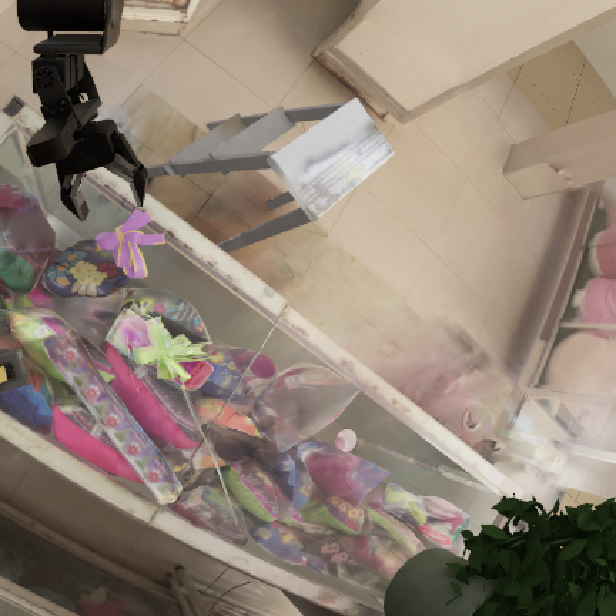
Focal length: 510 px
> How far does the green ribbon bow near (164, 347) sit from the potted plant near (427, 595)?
692 mm.
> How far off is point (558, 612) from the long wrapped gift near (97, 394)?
839 mm.
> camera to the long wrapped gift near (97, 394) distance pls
736 mm.
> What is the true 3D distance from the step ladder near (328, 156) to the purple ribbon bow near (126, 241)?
507 mm.
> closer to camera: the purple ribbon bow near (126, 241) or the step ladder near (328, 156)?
The purple ribbon bow.
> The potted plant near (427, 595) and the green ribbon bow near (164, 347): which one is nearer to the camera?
The green ribbon bow.
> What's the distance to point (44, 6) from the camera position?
451 mm.
